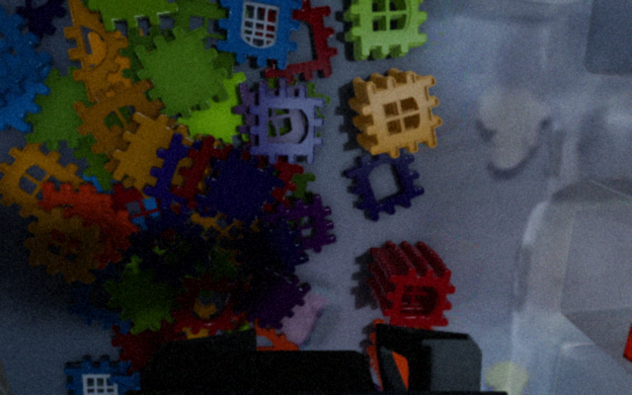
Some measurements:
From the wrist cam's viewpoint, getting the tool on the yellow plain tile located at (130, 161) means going up.
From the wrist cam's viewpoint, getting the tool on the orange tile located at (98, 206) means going up.
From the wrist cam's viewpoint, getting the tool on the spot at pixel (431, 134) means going up.
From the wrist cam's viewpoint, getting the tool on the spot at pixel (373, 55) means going up.
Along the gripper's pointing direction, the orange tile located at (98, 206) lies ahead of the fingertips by 0.081 metres.
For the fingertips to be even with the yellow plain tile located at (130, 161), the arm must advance 0.069 metres.
